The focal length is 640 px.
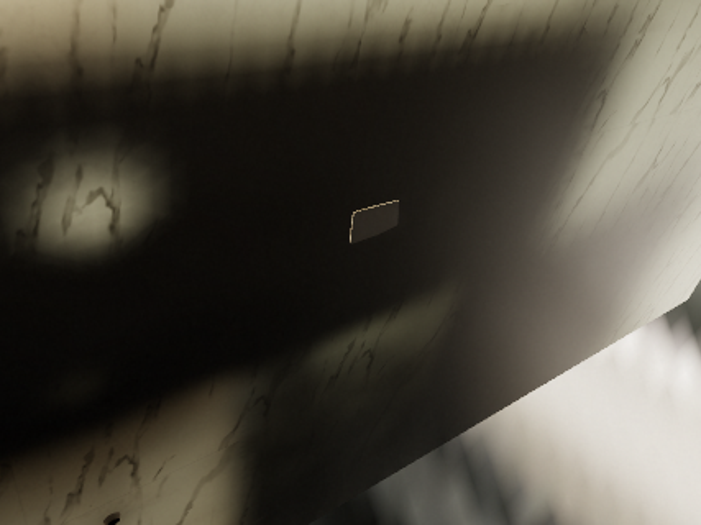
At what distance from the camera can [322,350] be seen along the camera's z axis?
1.509 metres

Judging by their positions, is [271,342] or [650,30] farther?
[650,30]

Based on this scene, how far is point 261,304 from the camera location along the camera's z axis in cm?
128.1

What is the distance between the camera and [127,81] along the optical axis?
0.854 m

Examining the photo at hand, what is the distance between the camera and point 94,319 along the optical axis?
3.446 feet

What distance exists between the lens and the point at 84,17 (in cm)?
77.7

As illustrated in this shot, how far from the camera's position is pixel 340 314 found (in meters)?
1.468

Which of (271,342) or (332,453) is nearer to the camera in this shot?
(271,342)

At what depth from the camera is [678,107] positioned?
6.317ft

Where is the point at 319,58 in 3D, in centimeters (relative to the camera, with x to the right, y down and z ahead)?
(-4.9, -32.3, 101.9)

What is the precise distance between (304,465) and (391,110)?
3.462ft

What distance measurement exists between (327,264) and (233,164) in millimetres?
365

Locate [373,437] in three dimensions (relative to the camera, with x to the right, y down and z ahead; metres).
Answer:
(0.070, 0.532, 1.958)

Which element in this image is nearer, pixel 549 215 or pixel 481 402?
pixel 549 215

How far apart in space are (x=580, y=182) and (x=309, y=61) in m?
1.083

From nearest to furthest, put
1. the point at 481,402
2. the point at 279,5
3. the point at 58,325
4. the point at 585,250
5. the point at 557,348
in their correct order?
1. the point at 279,5
2. the point at 58,325
3. the point at 585,250
4. the point at 481,402
5. the point at 557,348

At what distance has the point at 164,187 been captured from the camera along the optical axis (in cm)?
98.6

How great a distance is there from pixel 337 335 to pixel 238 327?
30.3cm

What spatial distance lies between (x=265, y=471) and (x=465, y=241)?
78.6 cm

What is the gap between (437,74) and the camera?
1.204m

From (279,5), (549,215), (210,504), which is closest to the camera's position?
(279,5)

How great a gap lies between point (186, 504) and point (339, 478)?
1.875 ft

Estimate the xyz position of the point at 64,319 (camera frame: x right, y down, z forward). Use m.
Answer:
(-0.445, 0.088, 1.015)
